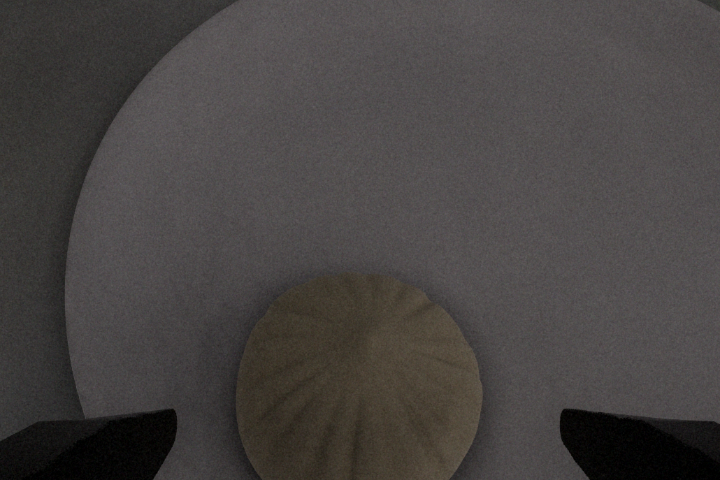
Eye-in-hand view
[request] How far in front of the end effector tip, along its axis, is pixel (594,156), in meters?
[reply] 0.107 meters.
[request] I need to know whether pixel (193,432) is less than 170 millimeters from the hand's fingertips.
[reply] Yes.
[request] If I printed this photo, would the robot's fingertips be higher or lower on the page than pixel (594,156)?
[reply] Lower.
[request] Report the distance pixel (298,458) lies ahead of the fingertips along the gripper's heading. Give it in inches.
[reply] 0.6 inches.
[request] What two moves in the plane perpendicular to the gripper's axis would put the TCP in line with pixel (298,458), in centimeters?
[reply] 1.8 centimeters to the left / 1.6 centimeters down.
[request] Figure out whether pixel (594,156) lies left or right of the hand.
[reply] Right.
